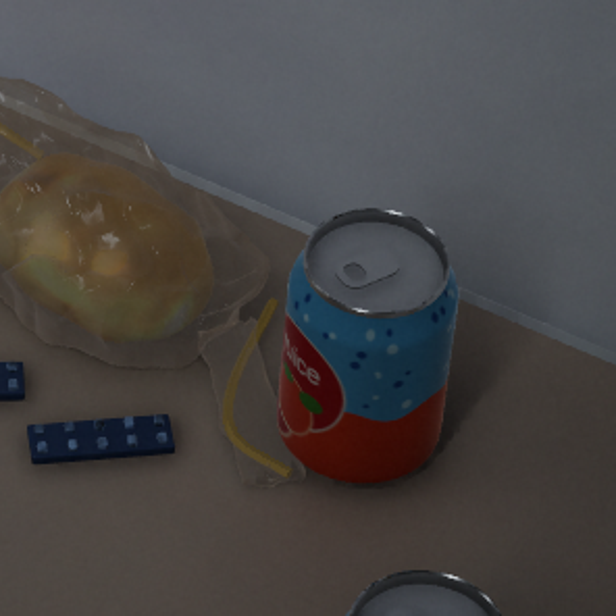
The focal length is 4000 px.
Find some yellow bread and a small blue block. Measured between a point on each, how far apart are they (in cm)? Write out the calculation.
Yellow bread: at (71, 192), depth ≈ 150.7 cm
Small blue block: at (82, 435), depth ≈ 148.7 cm
Offset in the image plane ≈ 9.1 cm
Depth offset = 150.7 − 148.7 = 2.0 cm
Total distance = √(offset in the image plane² + depth offset²) = √(9.1² + 2.0²) = 9.3 cm
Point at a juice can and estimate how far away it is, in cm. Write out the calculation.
Position in the image: (354, 398)
Edges: (355, 482), (380, 208)
Apparent size = √((380 − 355)² + (482 − 208)²) = 275 px
True size ≈ 10.2 cm
Depth = focal length × true size ÷ apparent size = 4000 × 10.2 ÷ 275 = 148.4 cm
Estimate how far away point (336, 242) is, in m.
1.442
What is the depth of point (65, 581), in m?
1.444
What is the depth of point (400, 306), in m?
1.420
